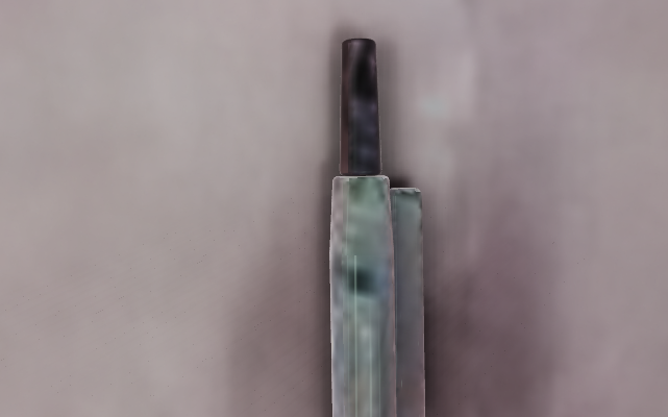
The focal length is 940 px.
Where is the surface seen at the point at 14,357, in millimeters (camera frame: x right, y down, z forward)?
(-52, 24, 155)

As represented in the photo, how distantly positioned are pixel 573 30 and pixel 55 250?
0.300 feet

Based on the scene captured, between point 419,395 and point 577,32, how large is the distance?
0.063 metres

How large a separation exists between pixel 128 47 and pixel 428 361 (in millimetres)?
71

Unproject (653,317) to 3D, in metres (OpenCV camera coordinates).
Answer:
(0.052, 0.018, 0.151)

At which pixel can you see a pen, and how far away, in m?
(392, 329), 0.145 m

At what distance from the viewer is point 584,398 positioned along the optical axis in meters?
0.152

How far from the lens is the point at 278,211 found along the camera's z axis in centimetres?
15.2

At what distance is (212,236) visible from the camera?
0.501 ft

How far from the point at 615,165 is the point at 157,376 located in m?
0.082

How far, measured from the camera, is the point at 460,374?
0.153 m

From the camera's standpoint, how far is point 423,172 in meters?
0.151

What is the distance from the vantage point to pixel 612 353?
15.2 cm

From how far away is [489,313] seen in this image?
15.2 cm

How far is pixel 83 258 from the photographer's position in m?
0.154
